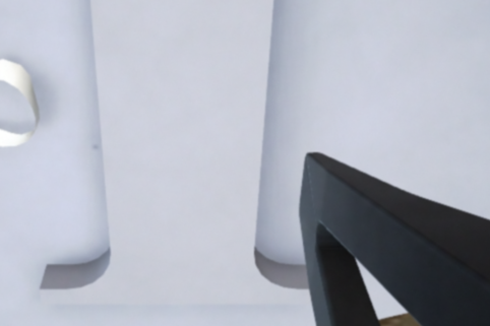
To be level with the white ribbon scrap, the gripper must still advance 8.6 cm.
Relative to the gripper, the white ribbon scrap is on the left.
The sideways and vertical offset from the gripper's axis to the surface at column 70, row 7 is 1.9 cm to the left and 0.6 cm up.
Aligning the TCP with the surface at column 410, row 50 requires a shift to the right.
